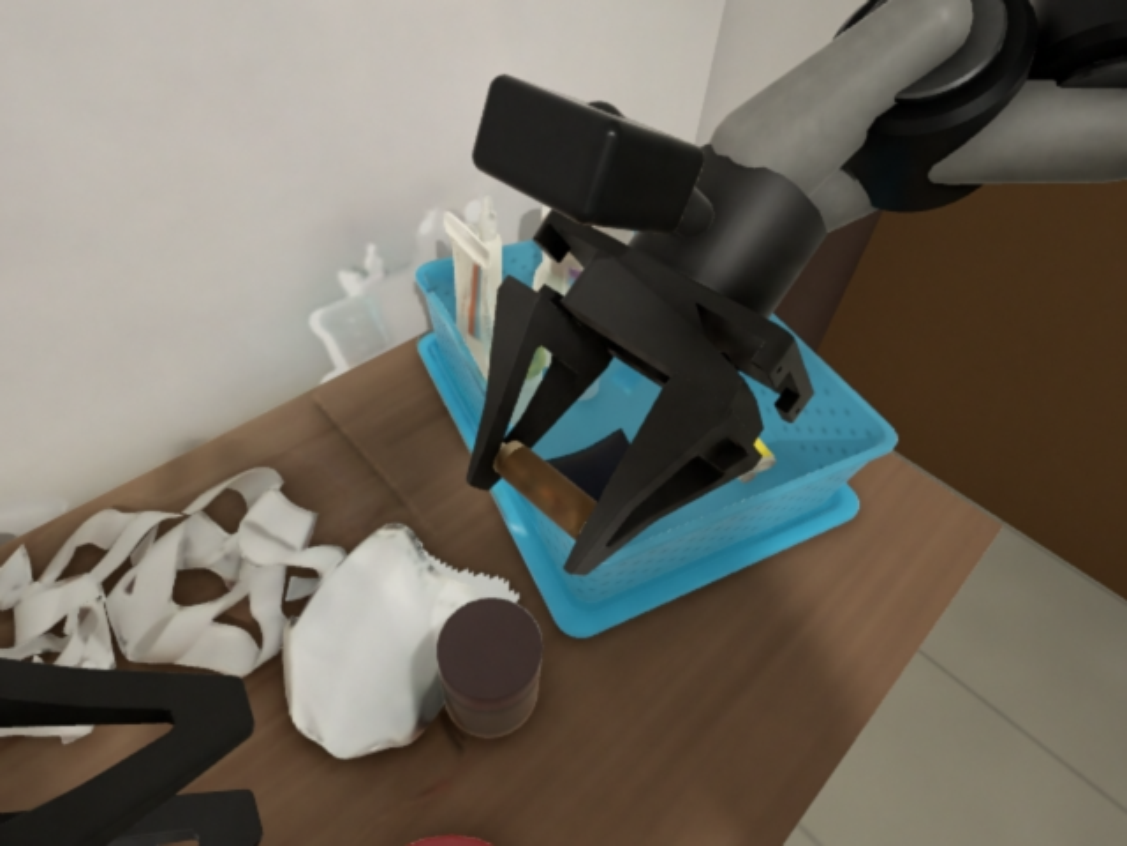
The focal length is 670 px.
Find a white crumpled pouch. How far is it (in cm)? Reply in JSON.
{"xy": [391, 667], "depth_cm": 36.8}
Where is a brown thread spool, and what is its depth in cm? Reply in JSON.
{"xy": [527, 478], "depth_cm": 24.8}
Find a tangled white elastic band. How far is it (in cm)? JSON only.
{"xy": [250, 549], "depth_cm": 40.9}
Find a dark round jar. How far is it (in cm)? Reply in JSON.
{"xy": [486, 728], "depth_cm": 35.5}
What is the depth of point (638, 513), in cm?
23.9
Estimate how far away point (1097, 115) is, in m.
0.189
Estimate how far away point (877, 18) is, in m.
0.195
